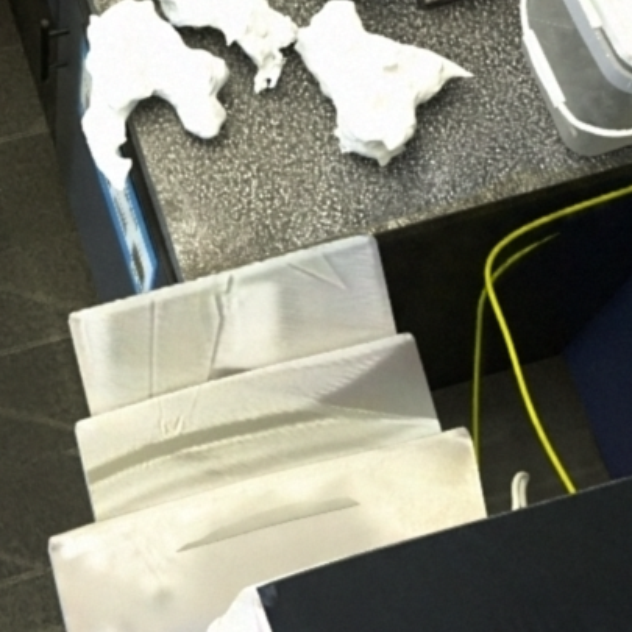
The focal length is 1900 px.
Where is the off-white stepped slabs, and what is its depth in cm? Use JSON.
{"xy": [208, 326], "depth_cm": 174.8}
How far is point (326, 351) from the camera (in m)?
1.77
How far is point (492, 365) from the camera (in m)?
2.65
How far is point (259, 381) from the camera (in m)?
1.75
